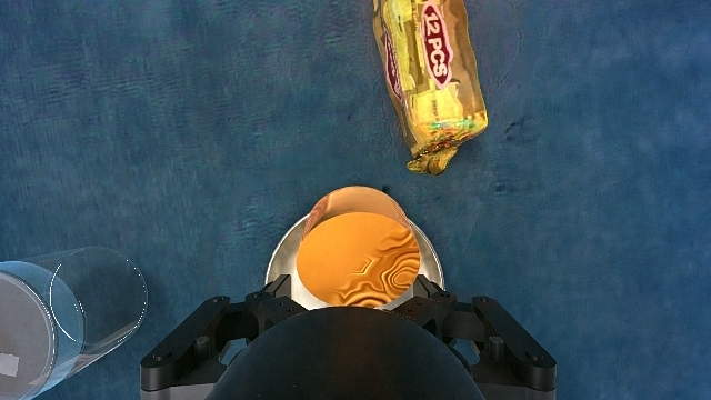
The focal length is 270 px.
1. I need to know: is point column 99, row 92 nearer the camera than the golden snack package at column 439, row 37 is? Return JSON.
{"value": false}
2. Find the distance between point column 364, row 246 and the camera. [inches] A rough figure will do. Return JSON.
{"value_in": 6}
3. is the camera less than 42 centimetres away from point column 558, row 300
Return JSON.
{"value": true}
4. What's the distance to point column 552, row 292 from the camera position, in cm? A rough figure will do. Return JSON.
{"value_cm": 22}
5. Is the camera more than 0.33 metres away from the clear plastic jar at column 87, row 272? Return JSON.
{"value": false}
